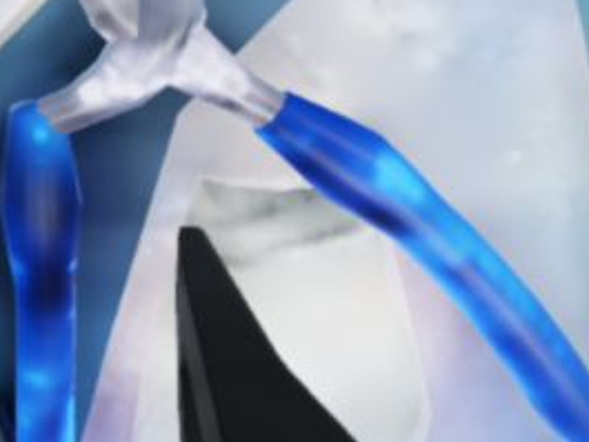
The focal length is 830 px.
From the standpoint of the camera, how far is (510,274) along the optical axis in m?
0.127

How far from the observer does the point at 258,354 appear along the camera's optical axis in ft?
0.267

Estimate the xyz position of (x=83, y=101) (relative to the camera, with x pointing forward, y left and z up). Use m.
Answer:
(0.103, 0.027, 0.015)

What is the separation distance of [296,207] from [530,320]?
0.037 metres

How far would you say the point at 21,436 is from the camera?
133mm

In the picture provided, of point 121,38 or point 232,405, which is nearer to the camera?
point 232,405

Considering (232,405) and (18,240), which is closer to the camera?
(232,405)

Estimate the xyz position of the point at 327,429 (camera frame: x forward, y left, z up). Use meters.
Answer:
(0.072, -0.002, -0.017)

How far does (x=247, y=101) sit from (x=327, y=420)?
0.048 meters

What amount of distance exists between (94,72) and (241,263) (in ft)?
0.128

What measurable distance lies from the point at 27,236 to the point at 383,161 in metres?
0.049

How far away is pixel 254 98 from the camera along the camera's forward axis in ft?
0.352

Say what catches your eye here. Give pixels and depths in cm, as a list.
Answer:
- blue handled pliers (43,185): 10.6 cm

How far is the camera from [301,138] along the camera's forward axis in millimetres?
109

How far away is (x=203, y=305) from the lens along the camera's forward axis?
0.292ft

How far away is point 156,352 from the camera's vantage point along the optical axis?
136mm

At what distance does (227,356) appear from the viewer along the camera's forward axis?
0.080m
